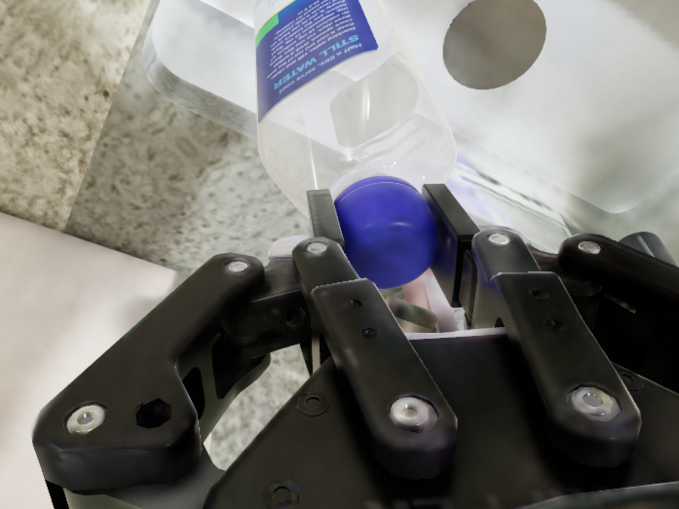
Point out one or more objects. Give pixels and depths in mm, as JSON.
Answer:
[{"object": "bottle", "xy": [346, 93], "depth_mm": 167}]

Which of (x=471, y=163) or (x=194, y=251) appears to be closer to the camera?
(x=194, y=251)

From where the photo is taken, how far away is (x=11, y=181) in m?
0.41

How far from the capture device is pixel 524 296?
103 mm

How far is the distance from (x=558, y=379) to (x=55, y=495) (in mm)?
79

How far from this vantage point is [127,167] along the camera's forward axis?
41.6 cm

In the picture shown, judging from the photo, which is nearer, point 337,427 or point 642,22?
point 337,427

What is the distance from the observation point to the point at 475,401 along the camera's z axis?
3.53 inches

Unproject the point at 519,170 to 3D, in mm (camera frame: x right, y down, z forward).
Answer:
(225, -106, 705)

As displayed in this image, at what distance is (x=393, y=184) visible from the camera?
157 millimetres

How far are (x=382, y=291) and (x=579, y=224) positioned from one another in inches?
12.11

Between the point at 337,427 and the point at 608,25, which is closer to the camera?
the point at 337,427

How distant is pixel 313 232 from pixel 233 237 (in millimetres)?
344

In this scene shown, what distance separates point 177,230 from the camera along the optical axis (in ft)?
1.52

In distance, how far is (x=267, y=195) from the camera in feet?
1.46

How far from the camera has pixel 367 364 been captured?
0.09m

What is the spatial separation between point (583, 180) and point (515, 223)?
215 mm

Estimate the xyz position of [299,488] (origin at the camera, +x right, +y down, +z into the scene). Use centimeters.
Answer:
(-0.5, 3.1, 7.5)
